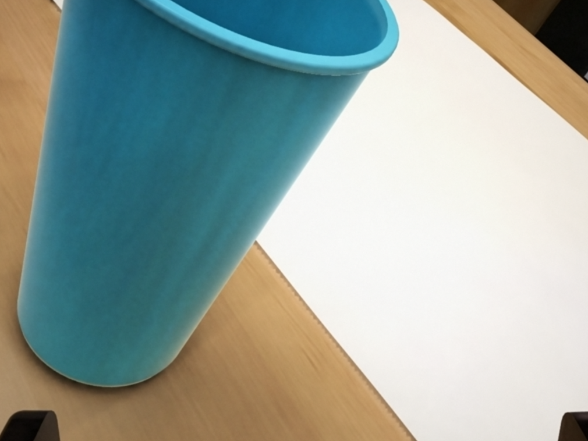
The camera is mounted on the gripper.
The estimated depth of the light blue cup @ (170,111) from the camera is 14.2 centimetres.
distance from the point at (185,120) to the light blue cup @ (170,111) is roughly 0.3 centimetres
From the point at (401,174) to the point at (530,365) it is 12.2 centimetres.
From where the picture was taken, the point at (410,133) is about 42.0 centimetres away.
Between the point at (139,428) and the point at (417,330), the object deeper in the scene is the point at (417,330).
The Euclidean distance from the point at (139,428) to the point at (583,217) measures 31.9 centimetres.
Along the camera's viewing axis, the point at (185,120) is 14.3 centimetres out.
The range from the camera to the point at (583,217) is 43.6 centimetres.
